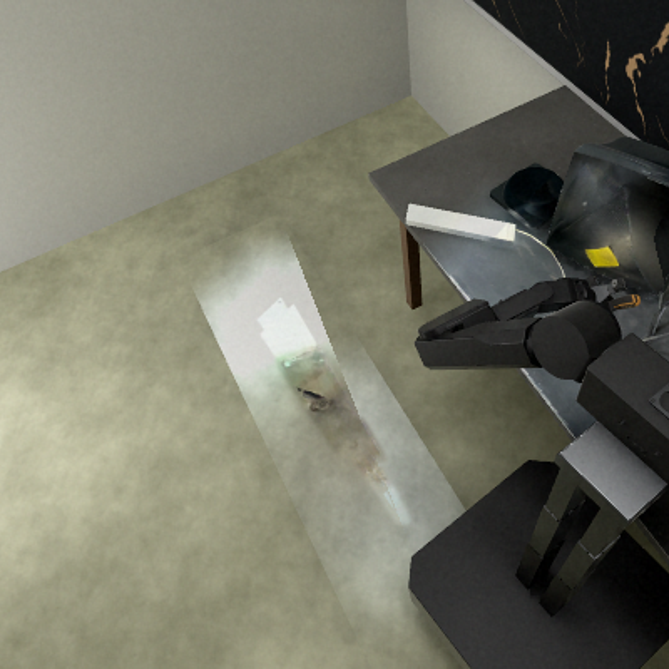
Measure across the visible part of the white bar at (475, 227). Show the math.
Actual span ≈ 33.1 cm
Edges: (406, 213), (514, 235)
Span in pixels = √((514 − 406)² + (235 − 213)²) = 110 px
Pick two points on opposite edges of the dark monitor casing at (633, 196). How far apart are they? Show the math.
Actual span ≈ 37.8 cm
Edges: (604, 275), (652, 145)
Span in pixels = √((652 − 604)² + (275 − 145)²) = 139 px
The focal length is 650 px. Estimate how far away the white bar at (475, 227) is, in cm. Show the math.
Depth = focal length × actual span ÷ span in pixels = 650 × 33.1 ÷ 110 = 195.6 cm
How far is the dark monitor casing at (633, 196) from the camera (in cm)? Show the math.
Depth = focal length × actual span ÷ span in pixels = 650 × 37.8 ÷ 139 = 176.8 cm
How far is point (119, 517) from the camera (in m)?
2.37
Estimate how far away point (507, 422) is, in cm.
241.9
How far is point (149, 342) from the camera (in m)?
2.79
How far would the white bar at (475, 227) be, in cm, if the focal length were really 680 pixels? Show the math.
Depth = focal length × actual span ÷ span in pixels = 680 × 33.1 ÷ 110 = 204.6 cm
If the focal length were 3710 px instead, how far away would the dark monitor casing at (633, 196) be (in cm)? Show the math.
Depth = focal length × actual span ÷ span in pixels = 3710 × 37.8 ÷ 139 = 1008.9 cm
